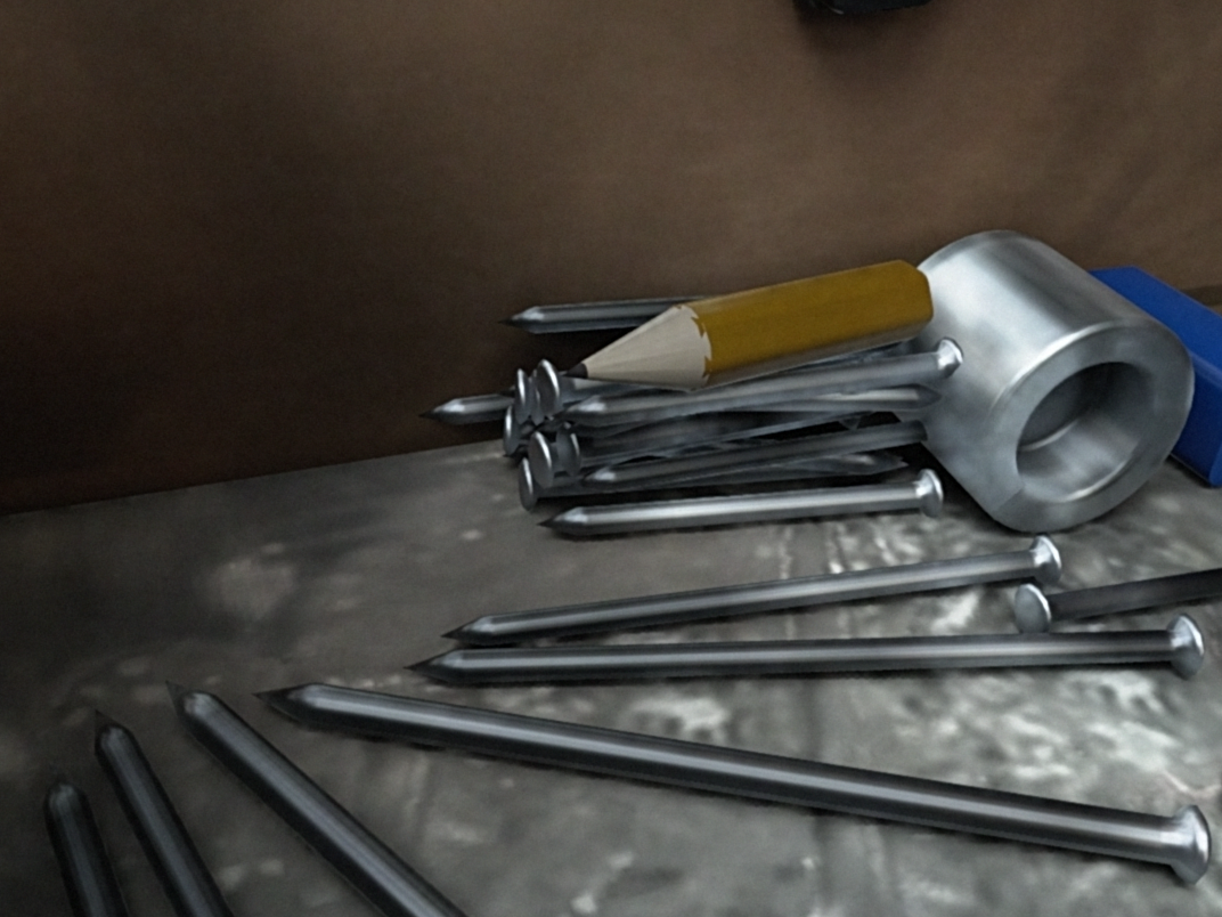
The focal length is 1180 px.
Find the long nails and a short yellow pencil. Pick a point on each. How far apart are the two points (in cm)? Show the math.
Long nails: pixel (692, 436), depth ≈ 10.1 cm
Short yellow pencil: pixel (660, 348), depth ≈ 9.1 cm
Gap across the image ≈ 0.8 cm
Depth gap = 10.1 - 9.1 = 1.0 cm
Distance = √(gap across the image² + depth gap²) = √(0.8² + 1.0²) = 1.3 cm
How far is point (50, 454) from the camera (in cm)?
9.9
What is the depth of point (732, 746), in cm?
8.5
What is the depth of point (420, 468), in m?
0.11
